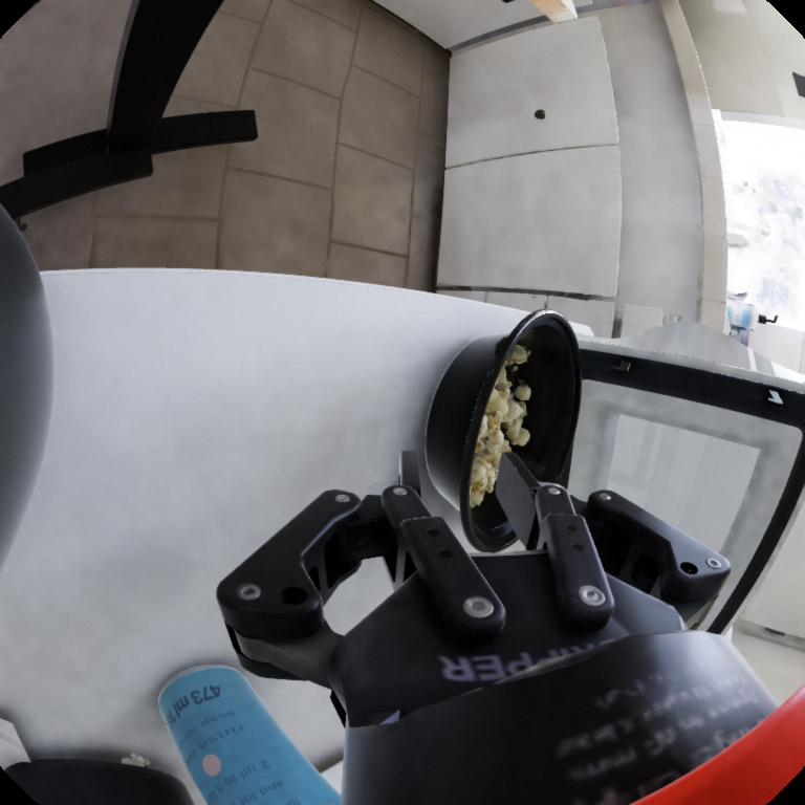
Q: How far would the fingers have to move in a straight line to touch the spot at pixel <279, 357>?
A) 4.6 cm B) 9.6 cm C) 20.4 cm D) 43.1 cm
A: B
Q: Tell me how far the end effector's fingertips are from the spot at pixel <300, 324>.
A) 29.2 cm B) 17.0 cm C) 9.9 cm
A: C
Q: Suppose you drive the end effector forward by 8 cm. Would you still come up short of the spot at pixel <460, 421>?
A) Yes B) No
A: B
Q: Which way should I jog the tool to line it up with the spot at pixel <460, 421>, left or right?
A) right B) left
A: A
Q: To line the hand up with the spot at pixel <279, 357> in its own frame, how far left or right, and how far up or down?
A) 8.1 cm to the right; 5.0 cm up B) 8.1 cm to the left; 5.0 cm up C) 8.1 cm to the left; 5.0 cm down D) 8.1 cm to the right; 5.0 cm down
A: B
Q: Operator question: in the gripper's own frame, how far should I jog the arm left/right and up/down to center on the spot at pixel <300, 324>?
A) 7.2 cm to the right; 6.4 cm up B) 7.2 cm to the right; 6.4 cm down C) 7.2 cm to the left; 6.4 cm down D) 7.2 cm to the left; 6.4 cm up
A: D
